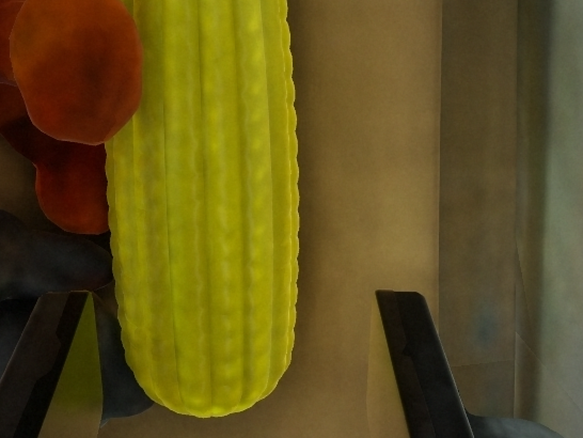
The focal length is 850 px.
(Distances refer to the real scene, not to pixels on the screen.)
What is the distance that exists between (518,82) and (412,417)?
94 mm

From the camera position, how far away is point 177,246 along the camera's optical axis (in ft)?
0.43

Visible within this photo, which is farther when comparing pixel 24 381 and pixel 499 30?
pixel 499 30

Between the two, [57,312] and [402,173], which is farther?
[402,173]

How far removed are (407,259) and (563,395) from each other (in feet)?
0.13

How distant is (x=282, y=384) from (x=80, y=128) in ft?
0.28

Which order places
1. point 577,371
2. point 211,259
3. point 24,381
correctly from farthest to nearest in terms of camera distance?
point 577,371 > point 211,259 > point 24,381

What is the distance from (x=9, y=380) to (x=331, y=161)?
0.08 meters

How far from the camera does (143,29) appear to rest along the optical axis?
4.86 inches

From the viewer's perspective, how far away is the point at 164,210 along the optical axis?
0.13m

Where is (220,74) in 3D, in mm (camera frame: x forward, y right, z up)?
(124, -10, 21)

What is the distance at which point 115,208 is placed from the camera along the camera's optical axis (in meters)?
0.14

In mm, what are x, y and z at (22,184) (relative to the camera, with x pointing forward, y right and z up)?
(163, -52, 7)

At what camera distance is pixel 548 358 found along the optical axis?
6.51 inches

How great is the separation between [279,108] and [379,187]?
0.03 metres

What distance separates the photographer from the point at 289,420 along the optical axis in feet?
0.58

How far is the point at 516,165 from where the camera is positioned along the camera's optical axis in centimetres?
17.2

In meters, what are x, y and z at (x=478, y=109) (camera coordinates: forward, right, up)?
(0.168, 0.036, 0.021)

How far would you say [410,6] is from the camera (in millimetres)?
147

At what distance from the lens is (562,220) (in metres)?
0.15

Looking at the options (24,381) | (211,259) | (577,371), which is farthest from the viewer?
(577,371)

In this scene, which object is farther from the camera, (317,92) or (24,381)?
(317,92)

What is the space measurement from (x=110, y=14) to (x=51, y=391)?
4.6 cm
